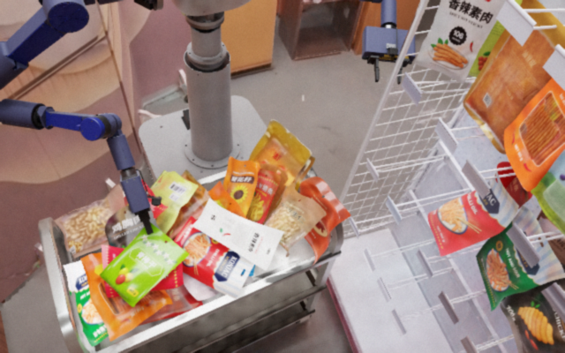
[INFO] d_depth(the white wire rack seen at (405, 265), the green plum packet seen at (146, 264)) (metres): 0.75
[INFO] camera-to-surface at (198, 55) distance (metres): 1.47
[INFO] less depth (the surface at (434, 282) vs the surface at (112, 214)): surface at (112, 214)
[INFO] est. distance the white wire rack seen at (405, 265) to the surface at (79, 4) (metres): 1.53
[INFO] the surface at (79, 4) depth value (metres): 0.93
